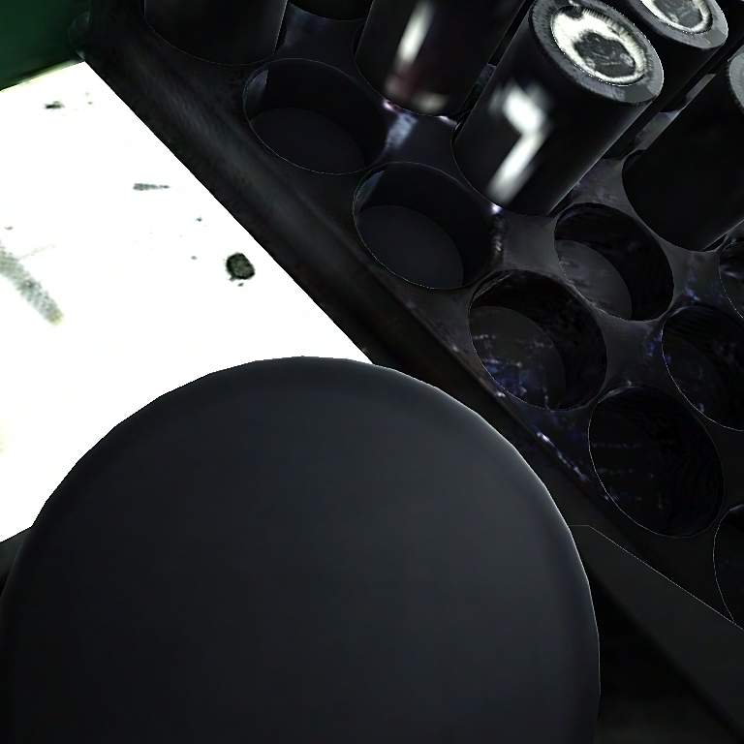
how far left or right do the fingers have to go to be in line with the black cylinder located at 609,81
(in inches) Answer: right: 4.0
How far to go forward till I'm level with the black cylinder located at 609,81, in inches? Number only. Answer: 8.1
wrist camera vertical offset from the gripper axis to the black cylinder located at 609,81
(in inches) Answer: up: 2.6
